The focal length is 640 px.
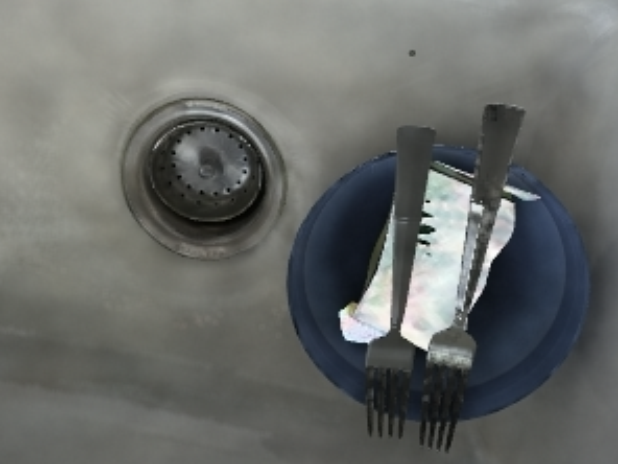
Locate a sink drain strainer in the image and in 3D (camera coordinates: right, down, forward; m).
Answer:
(182, 170), at (-0.093, -0.045, 0.467)

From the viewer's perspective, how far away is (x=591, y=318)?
0.373 m

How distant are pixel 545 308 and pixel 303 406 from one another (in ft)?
0.613

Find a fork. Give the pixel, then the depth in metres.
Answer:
[454, 350], 0.384 metres

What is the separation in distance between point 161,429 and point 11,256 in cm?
16.3

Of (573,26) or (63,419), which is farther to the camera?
(63,419)

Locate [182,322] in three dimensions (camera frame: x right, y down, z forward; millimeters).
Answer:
(-92, 66, 465)

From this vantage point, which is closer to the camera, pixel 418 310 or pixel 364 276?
pixel 418 310

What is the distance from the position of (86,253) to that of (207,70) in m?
0.157

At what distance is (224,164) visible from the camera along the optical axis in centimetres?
46.4

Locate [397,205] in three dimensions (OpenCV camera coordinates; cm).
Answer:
(4.8, -1.4, 34.8)

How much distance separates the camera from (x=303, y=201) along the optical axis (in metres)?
0.431

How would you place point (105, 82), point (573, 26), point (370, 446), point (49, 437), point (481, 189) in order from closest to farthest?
point (481, 189)
point (573, 26)
point (105, 82)
point (49, 437)
point (370, 446)

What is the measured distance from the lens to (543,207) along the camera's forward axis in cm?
37.1

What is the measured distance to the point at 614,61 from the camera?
36.9 centimetres

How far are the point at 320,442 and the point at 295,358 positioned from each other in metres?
0.063

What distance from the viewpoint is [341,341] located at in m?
0.419

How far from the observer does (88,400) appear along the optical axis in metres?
0.464

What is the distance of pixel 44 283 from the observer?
1.502ft
